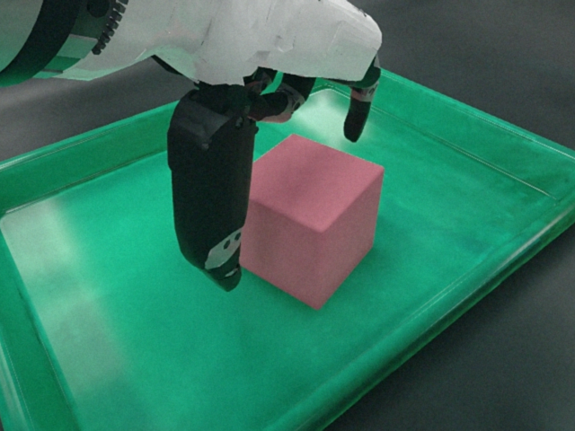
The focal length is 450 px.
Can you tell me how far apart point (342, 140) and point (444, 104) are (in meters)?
0.080

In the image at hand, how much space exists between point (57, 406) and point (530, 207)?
0.288 meters

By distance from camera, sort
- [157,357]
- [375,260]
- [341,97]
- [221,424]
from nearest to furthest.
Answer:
[221,424] → [157,357] → [375,260] → [341,97]

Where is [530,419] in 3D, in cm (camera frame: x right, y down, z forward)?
(10.4, 8.7, 19.6)

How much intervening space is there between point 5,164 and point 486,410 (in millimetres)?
312

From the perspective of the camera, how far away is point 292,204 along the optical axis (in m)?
0.209

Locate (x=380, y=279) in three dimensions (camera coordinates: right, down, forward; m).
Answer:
(0.051, 0.036, 0.251)

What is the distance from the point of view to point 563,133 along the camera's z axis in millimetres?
364

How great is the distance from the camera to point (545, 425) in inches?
7.63

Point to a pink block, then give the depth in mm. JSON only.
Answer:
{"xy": [310, 253], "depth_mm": 210}

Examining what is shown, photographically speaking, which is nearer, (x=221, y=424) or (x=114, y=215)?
(x=221, y=424)

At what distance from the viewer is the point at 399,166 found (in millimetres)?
330

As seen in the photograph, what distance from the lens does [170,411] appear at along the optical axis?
0.644 ft

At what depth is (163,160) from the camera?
341 mm

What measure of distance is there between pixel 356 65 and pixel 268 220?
8.4 cm

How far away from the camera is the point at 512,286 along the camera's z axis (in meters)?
0.250

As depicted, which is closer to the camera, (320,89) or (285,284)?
(285,284)

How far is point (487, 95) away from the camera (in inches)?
16.30
